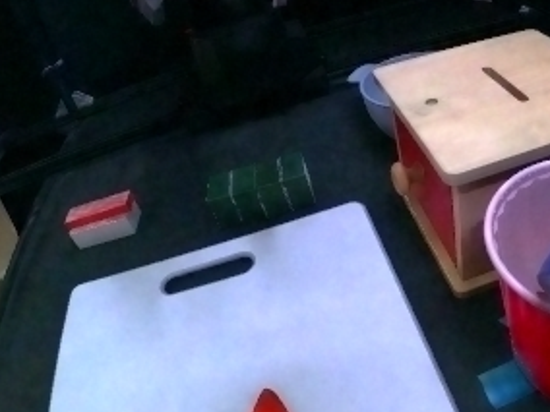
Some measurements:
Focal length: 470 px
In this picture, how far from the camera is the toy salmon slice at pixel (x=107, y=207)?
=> 45.1 centimeters
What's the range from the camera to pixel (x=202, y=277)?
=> 38.7 centimeters
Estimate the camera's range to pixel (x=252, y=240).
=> 39.3 centimeters
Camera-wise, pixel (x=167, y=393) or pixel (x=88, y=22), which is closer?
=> pixel (x=167, y=393)
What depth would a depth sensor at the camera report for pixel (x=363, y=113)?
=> 51.1 centimeters
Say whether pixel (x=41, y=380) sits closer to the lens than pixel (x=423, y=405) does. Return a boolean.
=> false
